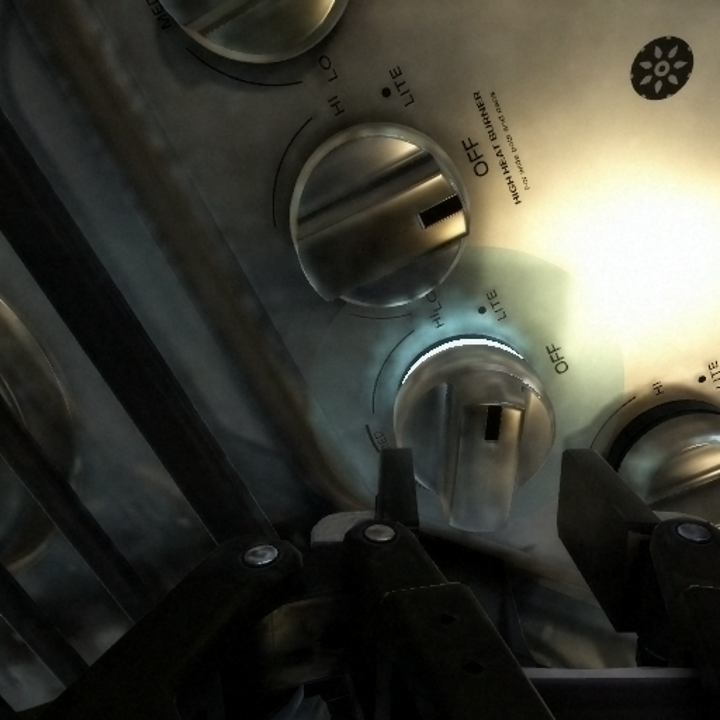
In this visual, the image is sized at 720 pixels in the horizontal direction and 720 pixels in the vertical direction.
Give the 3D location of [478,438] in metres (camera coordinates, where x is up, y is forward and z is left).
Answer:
(-0.019, 0.177, -0.028)

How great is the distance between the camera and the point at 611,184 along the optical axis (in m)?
0.194

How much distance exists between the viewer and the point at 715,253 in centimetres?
20.2

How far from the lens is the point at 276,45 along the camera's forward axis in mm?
157

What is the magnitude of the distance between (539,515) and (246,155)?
0.458ft

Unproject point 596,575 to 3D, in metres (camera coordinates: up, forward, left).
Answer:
(-0.042, 0.144, -0.046)

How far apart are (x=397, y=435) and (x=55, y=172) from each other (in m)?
0.131

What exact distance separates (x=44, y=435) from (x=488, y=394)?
0.164 meters

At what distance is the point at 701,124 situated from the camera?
18.9 centimetres

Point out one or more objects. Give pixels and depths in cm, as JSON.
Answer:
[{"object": "hob grate", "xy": [58, 239], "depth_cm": 16.8}, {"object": "stove knob", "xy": [461, 457], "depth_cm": 18.0}]

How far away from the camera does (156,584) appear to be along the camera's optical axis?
297mm

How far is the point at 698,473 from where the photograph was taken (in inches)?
7.93

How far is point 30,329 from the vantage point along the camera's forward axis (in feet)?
0.821

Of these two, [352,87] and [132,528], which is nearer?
[352,87]

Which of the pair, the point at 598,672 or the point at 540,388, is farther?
the point at 540,388

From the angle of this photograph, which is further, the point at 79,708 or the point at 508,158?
the point at 508,158

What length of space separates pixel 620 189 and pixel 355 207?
7.8 cm

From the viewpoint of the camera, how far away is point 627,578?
131 millimetres
